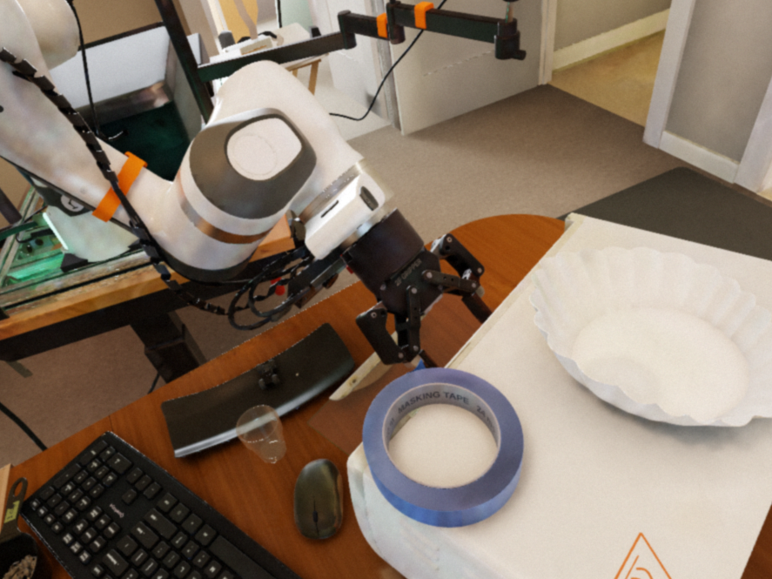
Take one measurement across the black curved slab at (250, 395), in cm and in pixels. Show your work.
Physical size: about 26.1 cm
Edges: (169, 435), (347, 348)
Apparent size = sqrt((347 - 169)^2 + (435 - 348)^2) = 198 px
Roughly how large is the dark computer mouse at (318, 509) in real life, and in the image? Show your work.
Physical size: about 8.8 cm
Edges: (318, 459), (318, 539)
Apparent size = 539 - 459 = 80 px
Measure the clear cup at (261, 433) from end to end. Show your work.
Physical size: about 7.2 cm
Edges: (249, 409), (275, 461)
Apparent size = sqrt((275 - 249)^2 + (461 - 409)^2) = 58 px
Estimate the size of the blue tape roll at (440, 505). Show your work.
Physical size: about 10.7 cm
Edges: (363, 424), (521, 469)
Apparent size = sqrt((521 - 363)^2 + (469 - 424)^2) = 164 px
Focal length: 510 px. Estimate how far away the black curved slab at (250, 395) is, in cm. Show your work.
Depth = focal length * physical size / apparent size = 510 * 26.1 / 198 = 67.2 cm
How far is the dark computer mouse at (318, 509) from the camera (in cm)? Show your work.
Depth = focal length * physical size / apparent size = 510 * 8.8 / 80 = 56.1 cm
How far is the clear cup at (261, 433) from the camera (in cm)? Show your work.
Depth = focal length * physical size / apparent size = 510 * 7.2 / 58 = 63.3 cm
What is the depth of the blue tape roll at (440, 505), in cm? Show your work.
Depth = focal length * physical size / apparent size = 510 * 10.7 / 164 = 33.3 cm
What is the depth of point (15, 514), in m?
0.603
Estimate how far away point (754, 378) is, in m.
0.343
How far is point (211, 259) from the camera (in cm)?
47.7
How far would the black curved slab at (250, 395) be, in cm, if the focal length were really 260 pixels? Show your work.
Depth = focal length * physical size / apparent size = 260 * 26.1 / 198 = 34.3 cm
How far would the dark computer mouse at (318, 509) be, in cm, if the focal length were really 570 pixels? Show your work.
Depth = focal length * physical size / apparent size = 570 * 8.8 / 80 = 62.7 cm
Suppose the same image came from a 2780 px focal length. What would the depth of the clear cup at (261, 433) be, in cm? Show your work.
Depth = focal length * physical size / apparent size = 2780 * 7.2 / 58 = 345.1 cm
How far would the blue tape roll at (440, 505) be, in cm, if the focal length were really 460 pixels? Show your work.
Depth = focal length * physical size / apparent size = 460 * 10.7 / 164 = 30.0 cm
